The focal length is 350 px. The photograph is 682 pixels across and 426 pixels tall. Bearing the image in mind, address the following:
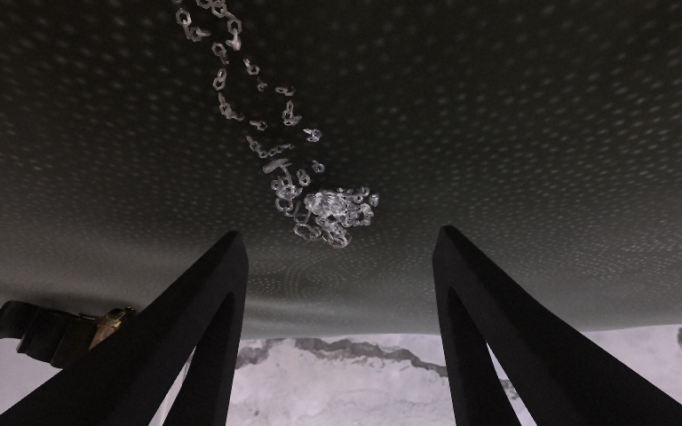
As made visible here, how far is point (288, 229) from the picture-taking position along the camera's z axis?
0.367 feet

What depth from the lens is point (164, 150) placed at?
0.250ft

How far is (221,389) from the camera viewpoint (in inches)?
3.14

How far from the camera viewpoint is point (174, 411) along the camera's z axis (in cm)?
7.6

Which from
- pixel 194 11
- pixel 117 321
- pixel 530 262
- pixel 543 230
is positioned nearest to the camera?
pixel 194 11

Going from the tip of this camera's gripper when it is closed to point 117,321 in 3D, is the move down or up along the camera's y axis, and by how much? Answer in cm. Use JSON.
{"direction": "down", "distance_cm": 5.5}

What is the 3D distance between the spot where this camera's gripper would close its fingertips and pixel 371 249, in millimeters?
37

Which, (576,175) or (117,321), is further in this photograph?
(117,321)

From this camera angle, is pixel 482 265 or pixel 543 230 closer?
pixel 482 265

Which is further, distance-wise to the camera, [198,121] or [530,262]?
[530,262]

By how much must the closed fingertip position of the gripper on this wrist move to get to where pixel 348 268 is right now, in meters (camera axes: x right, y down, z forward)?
(0.004, 0.015, 0.056)

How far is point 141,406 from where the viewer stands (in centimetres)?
4.9

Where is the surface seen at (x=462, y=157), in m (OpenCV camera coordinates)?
(0.027, -0.012, 0.078)

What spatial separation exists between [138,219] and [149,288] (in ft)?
0.306

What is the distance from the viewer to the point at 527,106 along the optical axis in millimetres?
64

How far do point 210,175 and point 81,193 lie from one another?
3.8cm

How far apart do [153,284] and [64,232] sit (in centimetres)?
6.4

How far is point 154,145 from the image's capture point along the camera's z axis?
75 mm

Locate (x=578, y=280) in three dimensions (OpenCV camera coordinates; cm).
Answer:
(11.3, 3.2, 16.7)

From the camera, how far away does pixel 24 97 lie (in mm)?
62

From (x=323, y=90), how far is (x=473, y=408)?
70mm

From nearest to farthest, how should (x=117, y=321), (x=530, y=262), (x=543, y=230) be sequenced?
(x=543, y=230) < (x=530, y=262) < (x=117, y=321)

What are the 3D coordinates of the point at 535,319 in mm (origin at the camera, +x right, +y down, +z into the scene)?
(30, 17, 54)

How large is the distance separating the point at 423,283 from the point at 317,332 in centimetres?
18.0

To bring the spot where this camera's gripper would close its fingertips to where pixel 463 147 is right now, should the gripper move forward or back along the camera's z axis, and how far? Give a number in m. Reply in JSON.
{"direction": "back", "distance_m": 0.020}

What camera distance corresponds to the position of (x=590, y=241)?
12.3 centimetres

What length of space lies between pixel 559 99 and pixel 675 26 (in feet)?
0.055
